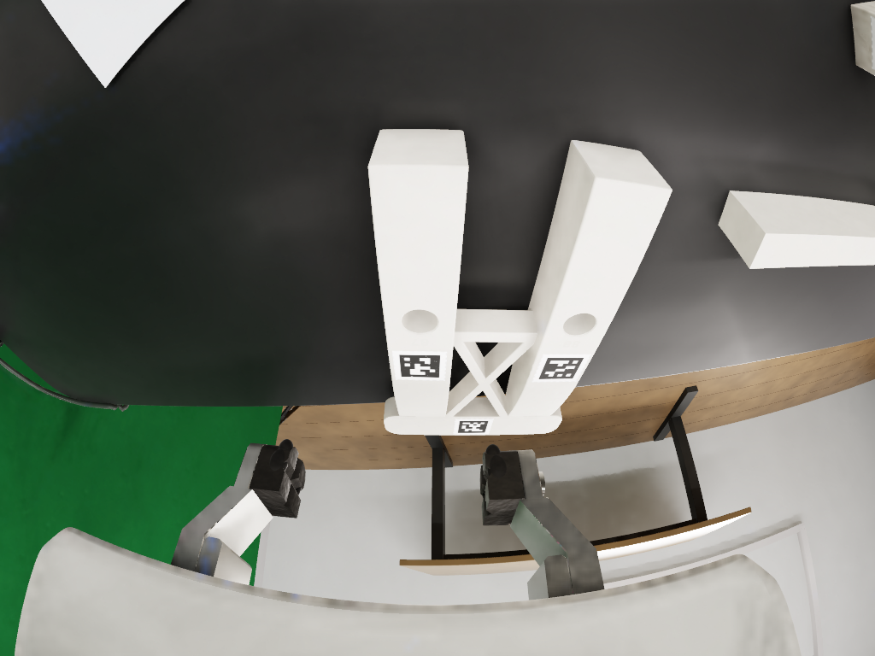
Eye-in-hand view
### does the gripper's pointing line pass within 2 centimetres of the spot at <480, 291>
nope

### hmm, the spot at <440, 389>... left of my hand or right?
right

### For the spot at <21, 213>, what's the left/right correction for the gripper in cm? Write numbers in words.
twenty-three centimetres left

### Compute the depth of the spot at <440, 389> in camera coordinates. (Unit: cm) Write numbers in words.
twenty-one centimetres

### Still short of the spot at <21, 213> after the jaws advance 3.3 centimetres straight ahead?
yep

